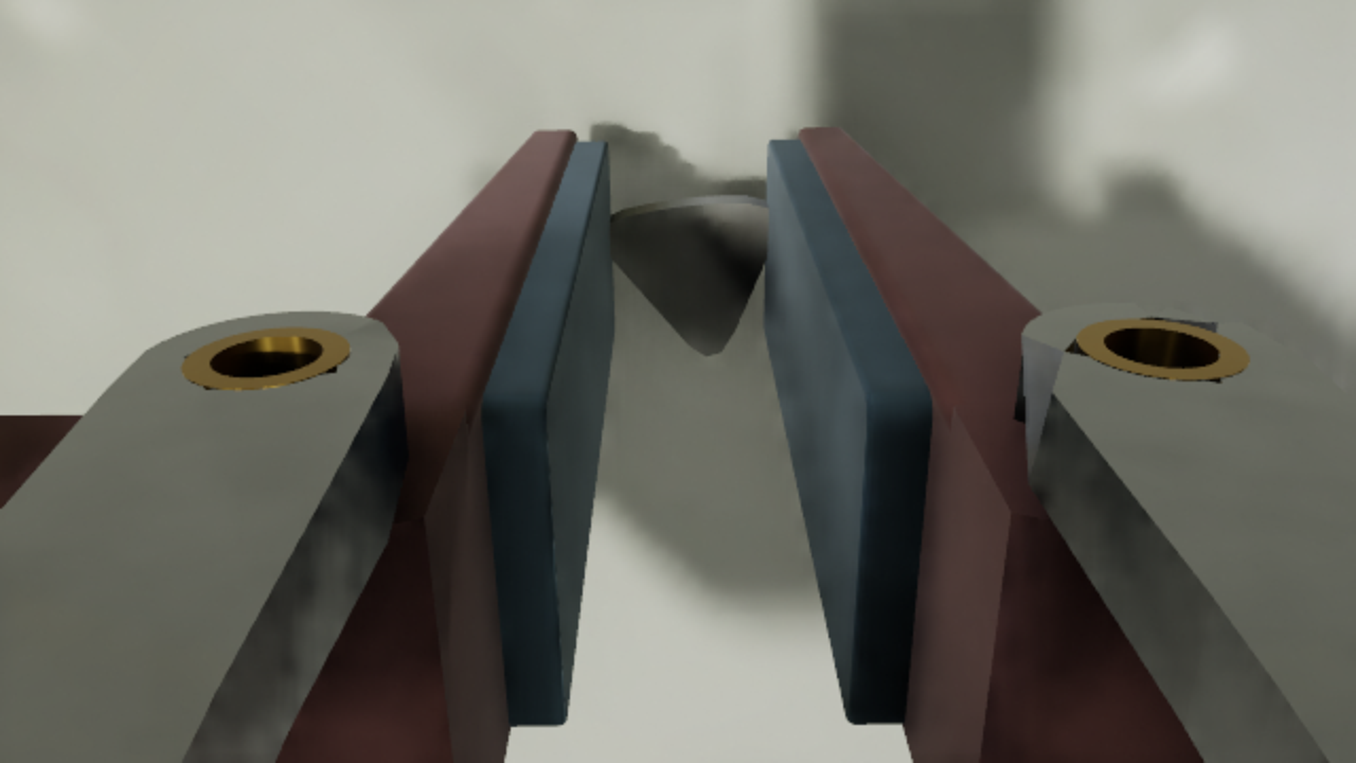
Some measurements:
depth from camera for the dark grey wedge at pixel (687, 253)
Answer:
10.6 cm
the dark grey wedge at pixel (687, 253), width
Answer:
1.3 cm
